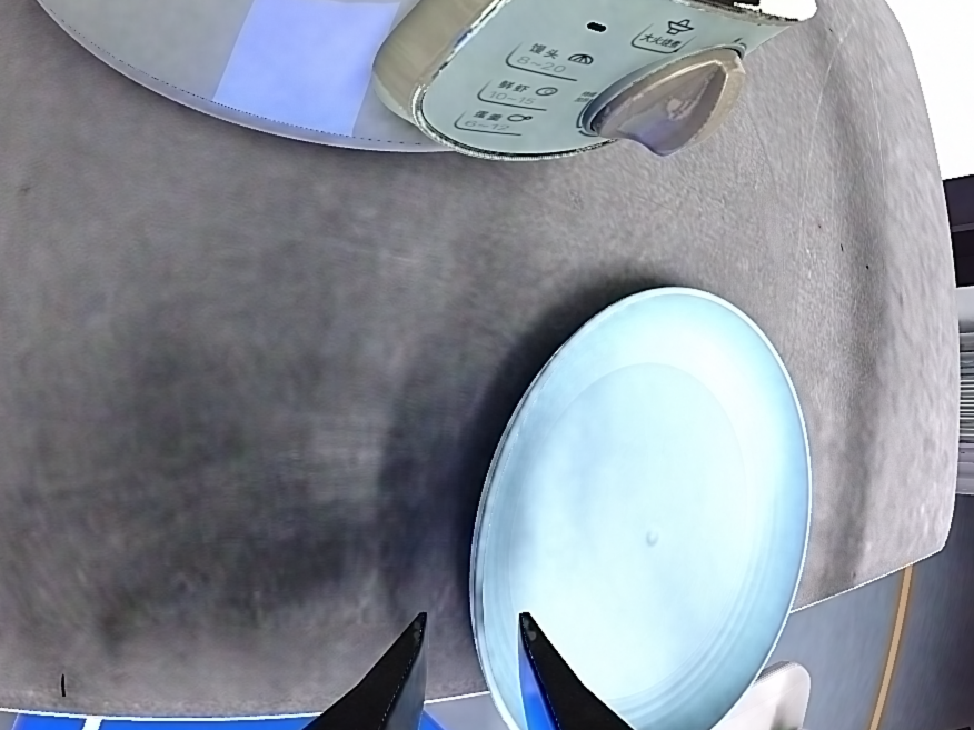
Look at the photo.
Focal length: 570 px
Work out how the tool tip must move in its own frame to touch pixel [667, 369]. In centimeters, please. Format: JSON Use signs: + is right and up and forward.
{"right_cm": 7.9, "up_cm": 4.8, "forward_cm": 9.8}
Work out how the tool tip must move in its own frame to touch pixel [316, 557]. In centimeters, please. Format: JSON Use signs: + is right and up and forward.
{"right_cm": -4.6, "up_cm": 1.5, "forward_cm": 1.1}
